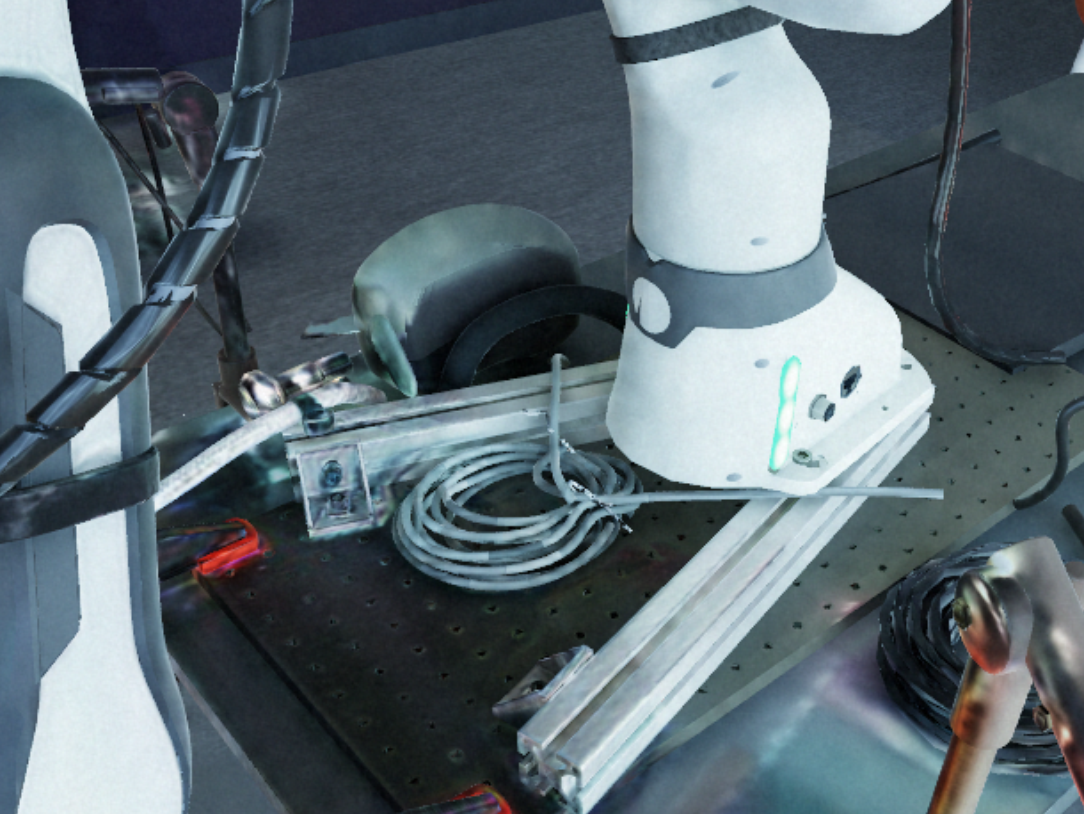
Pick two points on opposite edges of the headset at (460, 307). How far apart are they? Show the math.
Actual size ~ 12.1 cm
Opposite edges: (428, 216), (482, 371)
Apparent size = sqrt((482 - 428)**2 + (371 - 216)**2) = 164 px
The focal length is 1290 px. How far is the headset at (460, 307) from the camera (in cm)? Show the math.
Distance = focal length * actual size / apparent size = 1290 * 12.1 / 164 = 95.2 cm
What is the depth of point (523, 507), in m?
0.833
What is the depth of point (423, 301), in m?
0.884
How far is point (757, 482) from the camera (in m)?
0.785
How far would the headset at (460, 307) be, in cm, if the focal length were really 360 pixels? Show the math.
Distance = focal length * actual size / apparent size = 360 * 12.1 / 164 = 26.6 cm
